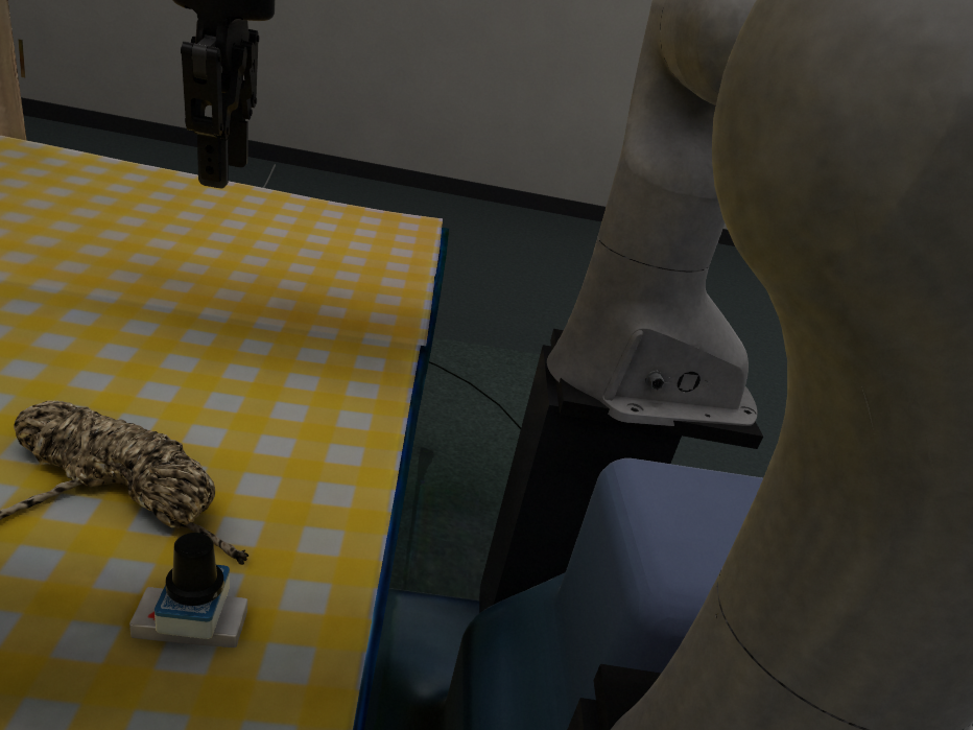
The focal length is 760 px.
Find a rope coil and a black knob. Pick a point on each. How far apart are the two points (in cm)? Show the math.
Rope coil: pixel (52, 440), depth ≈ 52.8 cm
Black knob: pixel (186, 586), depth ≈ 41.6 cm
Offset across the image ≈ 15.9 cm
Depth offset = 52.8 - 41.6 = 11.2 cm
Distance = √(offset across the image² + depth offset²) = √(15.9² + 11.2²) = 19.4 cm
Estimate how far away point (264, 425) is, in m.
0.632
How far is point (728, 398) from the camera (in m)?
0.768
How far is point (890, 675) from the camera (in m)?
0.265
